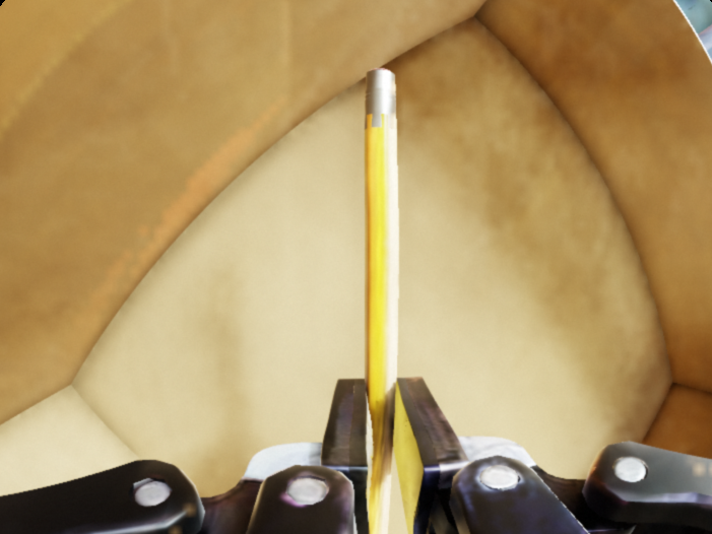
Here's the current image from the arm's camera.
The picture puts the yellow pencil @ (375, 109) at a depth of 6.5 centimeters.
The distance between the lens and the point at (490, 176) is 13.9 centimeters.
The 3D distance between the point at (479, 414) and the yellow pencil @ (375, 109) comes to 14.6 centimeters.
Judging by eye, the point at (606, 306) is 15.8 centimeters from the camera.
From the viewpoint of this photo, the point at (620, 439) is 16.9 centimeters away.
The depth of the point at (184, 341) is 11.2 centimeters.
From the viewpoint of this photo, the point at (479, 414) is 13.8 centimeters away.
